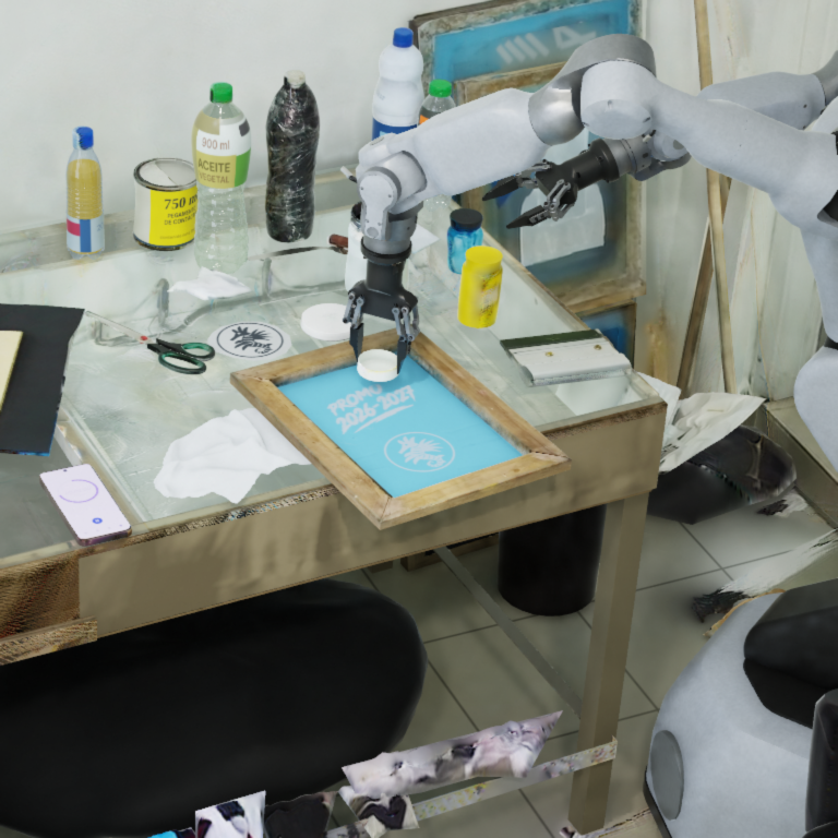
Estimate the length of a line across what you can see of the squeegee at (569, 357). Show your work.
Real size ≈ 15.5 cm
Opposite edges: (514, 363), (617, 352)
Size in the image = √((617 - 514)² + (363 - 352)²) = 104 px
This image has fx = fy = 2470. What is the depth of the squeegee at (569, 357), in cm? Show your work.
Distance from the camera = focal length × real size / size in the image = 2470 × 15.5 / 104 = 368.1 cm
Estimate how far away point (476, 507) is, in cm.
337.1
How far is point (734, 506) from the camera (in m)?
4.582
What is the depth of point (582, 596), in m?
4.324
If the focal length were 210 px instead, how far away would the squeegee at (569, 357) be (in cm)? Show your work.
Distance from the camera = focal length × real size / size in the image = 210 × 15.5 / 104 = 31.3 cm
